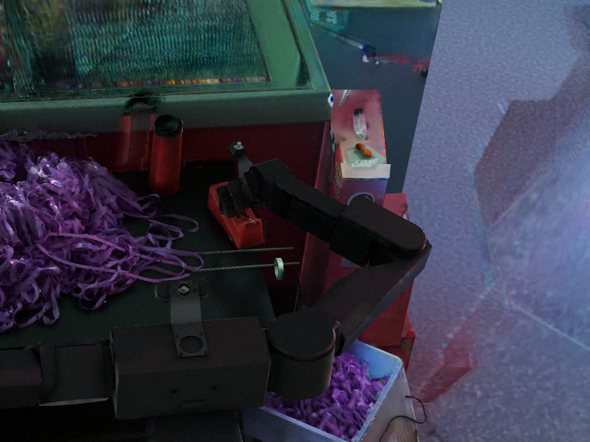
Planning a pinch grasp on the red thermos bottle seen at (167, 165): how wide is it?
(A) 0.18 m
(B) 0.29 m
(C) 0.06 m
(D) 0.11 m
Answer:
(C) 0.06 m
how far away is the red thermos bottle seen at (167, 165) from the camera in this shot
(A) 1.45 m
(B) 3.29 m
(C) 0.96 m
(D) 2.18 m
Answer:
(B) 3.29 m
